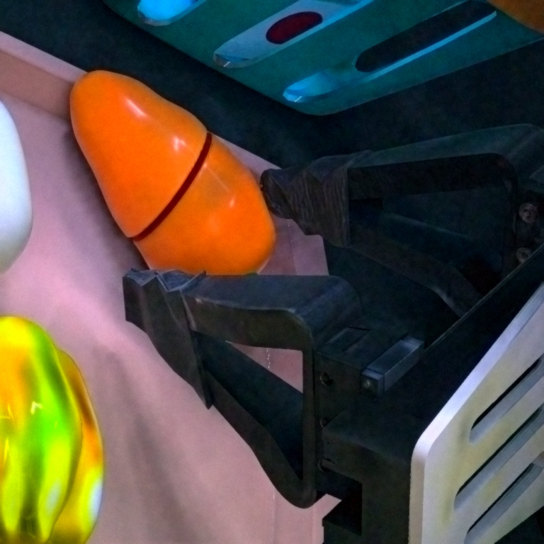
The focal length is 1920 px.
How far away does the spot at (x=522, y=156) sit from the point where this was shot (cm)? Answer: In this image, the depth of the spot at (x=522, y=156) is roughly 48.9 centimeters.
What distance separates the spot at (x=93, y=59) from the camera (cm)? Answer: From where the picture was taken, the spot at (x=93, y=59) is about 55.3 centimeters away.
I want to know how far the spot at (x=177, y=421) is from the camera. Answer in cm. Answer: The depth of the spot at (x=177, y=421) is 50.8 centimeters.
